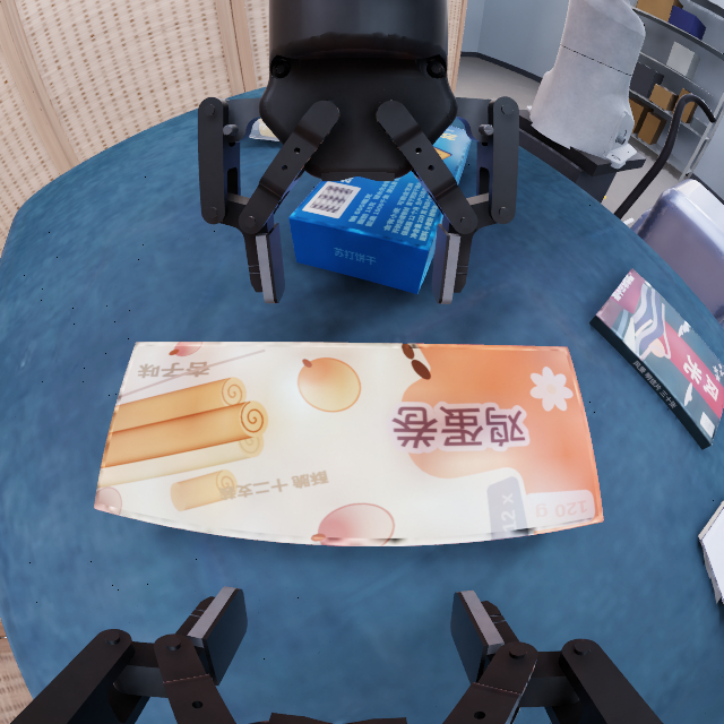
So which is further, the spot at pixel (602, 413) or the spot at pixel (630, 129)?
spot at pixel (630, 129)
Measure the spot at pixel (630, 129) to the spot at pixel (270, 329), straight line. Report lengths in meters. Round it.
0.62
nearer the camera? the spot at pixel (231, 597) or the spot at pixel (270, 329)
spot at pixel (231, 597)
